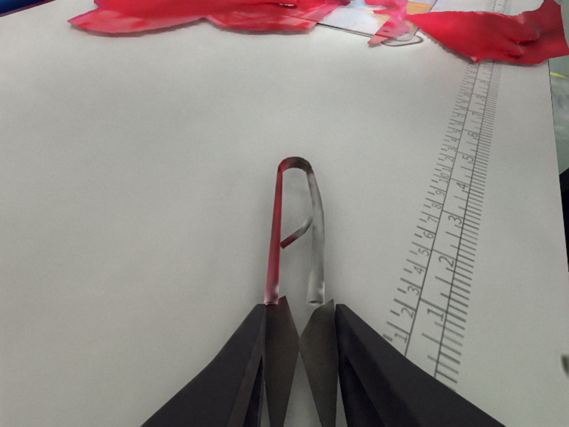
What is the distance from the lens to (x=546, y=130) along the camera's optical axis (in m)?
0.16

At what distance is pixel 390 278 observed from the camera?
105mm

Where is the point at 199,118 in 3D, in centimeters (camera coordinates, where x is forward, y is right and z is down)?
(17.2, -5.9, -6.6)

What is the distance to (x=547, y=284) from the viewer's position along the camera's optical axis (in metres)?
0.10

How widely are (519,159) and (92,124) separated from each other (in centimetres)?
27.2

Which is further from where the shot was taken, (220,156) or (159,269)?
(220,156)

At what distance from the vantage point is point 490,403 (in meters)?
0.08

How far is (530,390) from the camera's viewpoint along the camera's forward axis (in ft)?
0.27

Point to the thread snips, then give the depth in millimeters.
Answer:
(321, 365), 76 millimeters

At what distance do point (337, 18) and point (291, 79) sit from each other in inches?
5.51

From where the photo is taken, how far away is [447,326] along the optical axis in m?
0.09

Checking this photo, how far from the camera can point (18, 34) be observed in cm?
25.6

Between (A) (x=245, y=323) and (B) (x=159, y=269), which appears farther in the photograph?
(B) (x=159, y=269)

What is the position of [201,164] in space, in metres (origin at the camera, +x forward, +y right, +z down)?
(0.145, -0.048, -0.028)

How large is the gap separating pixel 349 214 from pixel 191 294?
0.266 ft

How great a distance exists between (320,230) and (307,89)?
0.14 metres

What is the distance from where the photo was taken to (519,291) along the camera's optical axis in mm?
102
